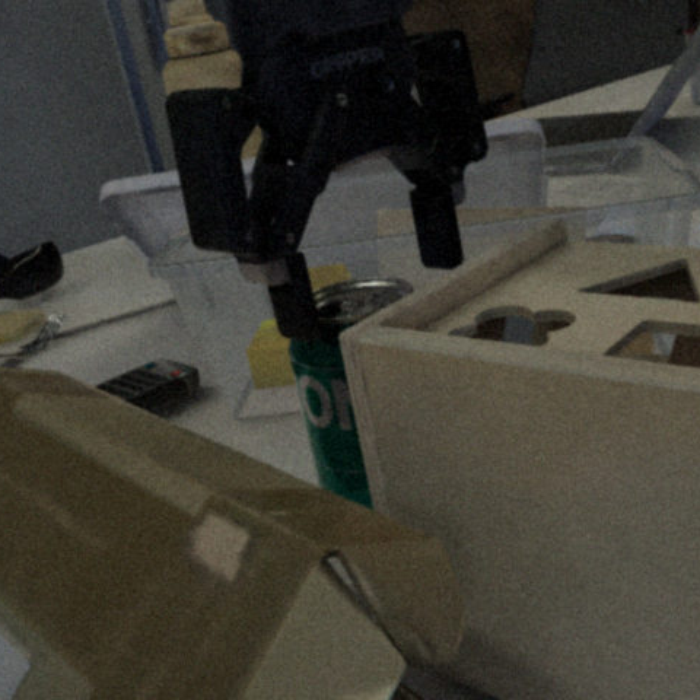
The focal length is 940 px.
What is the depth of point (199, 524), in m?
0.268
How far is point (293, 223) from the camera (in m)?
0.358
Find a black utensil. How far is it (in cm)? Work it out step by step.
Pixel: (45, 271)
Edges: (10, 258), (28, 297)
Size in the image = √((28 - 10)² + (297 - 258)²) = 43 px
Actual size ≈ 4.2 cm
Depth = focal length · actual size / size in the image = 940 · 4.2 / 43 = 91.8 cm
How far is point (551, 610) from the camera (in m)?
0.308
